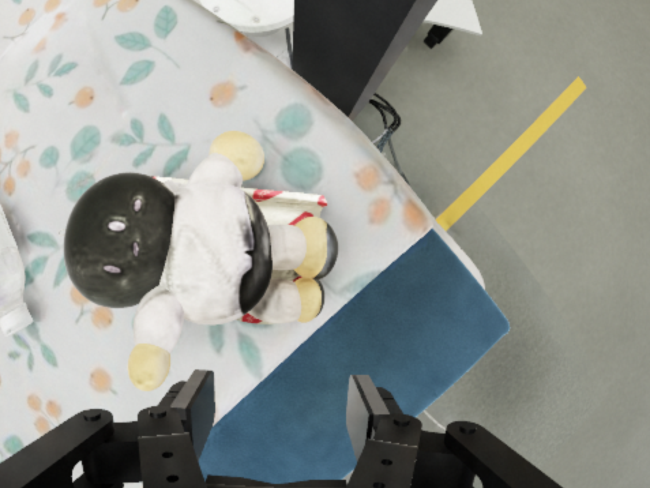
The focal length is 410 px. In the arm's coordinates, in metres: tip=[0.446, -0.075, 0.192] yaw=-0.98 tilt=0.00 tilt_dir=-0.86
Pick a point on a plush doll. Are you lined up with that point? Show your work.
Plush doll: pixel (222, 244)
Going straight down, the gripper lands at: (284, 322)
Gap right in the image ≈ -0.036 m
Gap up in the image ≈ 0.053 m
Image right, in the arm's axes = (cos(yaw), sin(yaw)) = (cos(-0.98), sin(-0.98)) = (0.557, -0.830)
Image up, in the arm's axes = (-sin(yaw), cos(yaw)) = (0.830, 0.557)
Move = gap right × image right + gap up × image up = -0.036 × (0.557, -0.830) + 0.053 × (0.830, 0.557) = (0.024, 0.059) m
Goal = tip + move = (0.446, -0.075) + (0.024, 0.059) = (0.470, -0.016) m
Distance to move = √(0.024² + 0.059²) = 0.064 m
Lined up (within 0.02 m)? 0.064 ≥ 0.02, so no
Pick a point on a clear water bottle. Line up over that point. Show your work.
Clear water bottle: pixel (2, 277)
Going straight down, the gripper lands at: (284, 322)
Gap right in the image ≈ -0.234 m
Gap up in the image ≈ 0.025 m
Image right, in the arm's axes = (cos(yaw), sin(yaw)) = (cos(-0.98), sin(-0.98)) = (0.557, -0.830)
Image up, in the arm's axes = (-sin(yaw), cos(yaw)) = (0.830, 0.557)
Move = gap right × image right + gap up × image up = -0.234 × (0.557, -0.830) + 0.025 × (0.830, 0.557) = (-0.110, 0.208) m
Goal = tip + move = (0.446, -0.075) + (-0.110, 0.208) = (0.336, 0.133) m
Distance to move = √((-0.110)² + 0.208²) = 0.235 m
Lined up before the move (within 0.02 m)? 0.235 ≥ 0.02, so no
